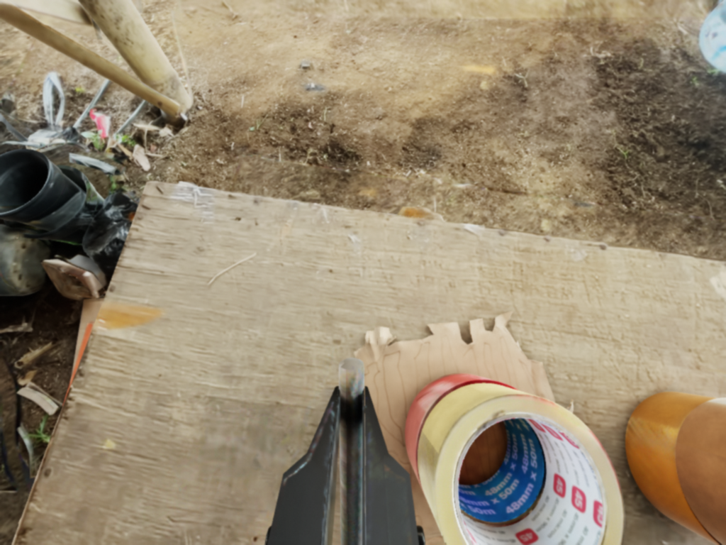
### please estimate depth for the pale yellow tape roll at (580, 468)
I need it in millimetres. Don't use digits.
one hundred sixty-one millimetres

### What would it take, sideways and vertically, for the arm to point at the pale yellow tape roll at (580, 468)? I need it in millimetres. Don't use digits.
one hundred twenty-eight millimetres right, eighty-six millimetres down

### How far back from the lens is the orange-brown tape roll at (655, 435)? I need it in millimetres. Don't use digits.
two hundred twenty-four millimetres

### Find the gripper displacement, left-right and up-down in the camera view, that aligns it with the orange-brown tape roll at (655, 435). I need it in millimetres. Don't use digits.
two hundred thirty-six millimetres right, one hundred thirty millimetres down

